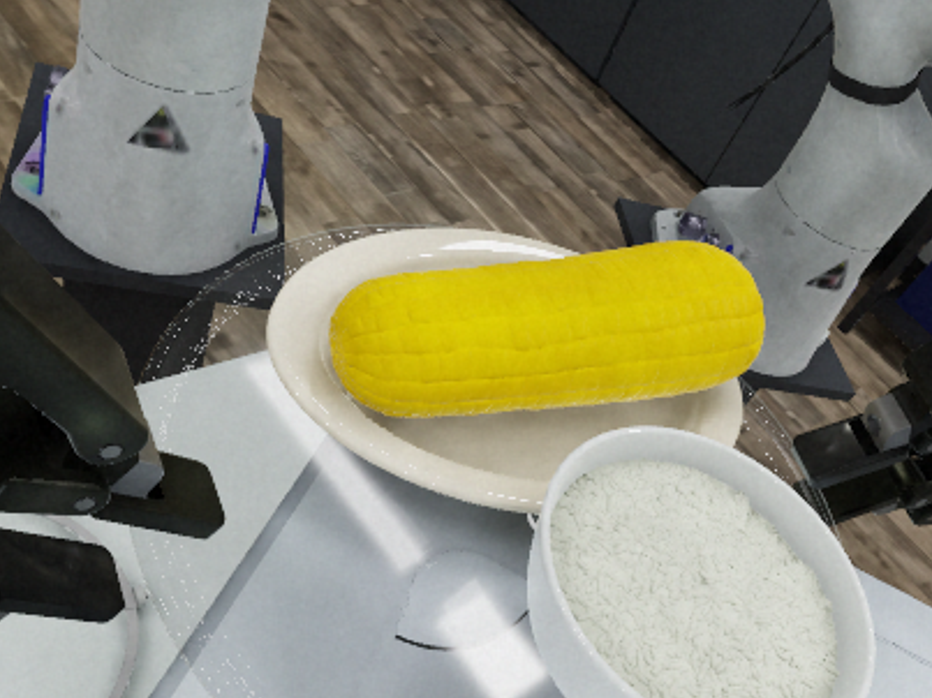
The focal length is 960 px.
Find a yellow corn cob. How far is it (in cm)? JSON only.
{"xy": [454, 336], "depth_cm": 29.0}
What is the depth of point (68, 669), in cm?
49.4
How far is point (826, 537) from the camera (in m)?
0.283
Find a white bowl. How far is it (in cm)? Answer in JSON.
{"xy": [607, 692], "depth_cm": 22.7}
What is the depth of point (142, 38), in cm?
56.8
